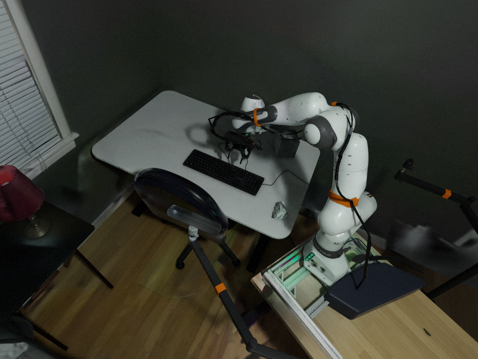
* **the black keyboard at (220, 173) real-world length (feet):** 1.5
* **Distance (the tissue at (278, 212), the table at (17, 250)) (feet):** 3.9
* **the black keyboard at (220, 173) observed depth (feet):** 5.4
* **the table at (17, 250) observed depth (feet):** 4.2
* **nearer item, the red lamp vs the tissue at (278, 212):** red lamp
